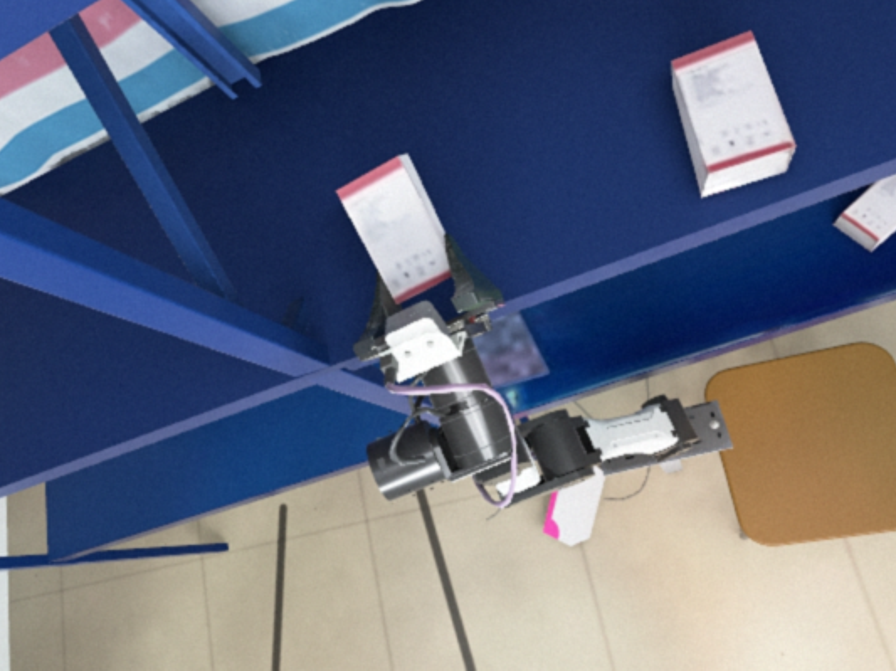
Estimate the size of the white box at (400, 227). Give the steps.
Physical span ~ 12.2 cm
Edges: (371, 171), (431, 287)
Span in the image = sqrt((431 - 371)**2 + (287 - 171)**2) = 131 px
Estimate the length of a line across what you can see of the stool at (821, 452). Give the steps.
Physical span ~ 34.9 cm
Edges: (801, 353), (839, 537)
Span in the image = sqrt((839 - 801)**2 + (537 - 353)**2) = 188 px
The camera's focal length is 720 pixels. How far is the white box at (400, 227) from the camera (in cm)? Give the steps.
Distance = focal length * physical span / span in the image = 720 * 12.2 / 131 = 67.1 cm
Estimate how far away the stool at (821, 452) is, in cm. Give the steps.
Distance = focal length * physical span / span in the image = 720 * 34.9 / 188 = 133.7 cm
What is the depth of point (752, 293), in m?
1.217
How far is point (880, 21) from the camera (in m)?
0.651
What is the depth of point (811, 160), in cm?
64.6
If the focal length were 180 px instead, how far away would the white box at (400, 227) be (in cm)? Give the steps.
Distance = focal length * physical span / span in the image = 180 * 12.2 / 131 = 16.8 cm
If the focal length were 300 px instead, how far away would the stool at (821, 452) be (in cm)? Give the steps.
Distance = focal length * physical span / span in the image = 300 * 34.9 / 188 = 55.7 cm
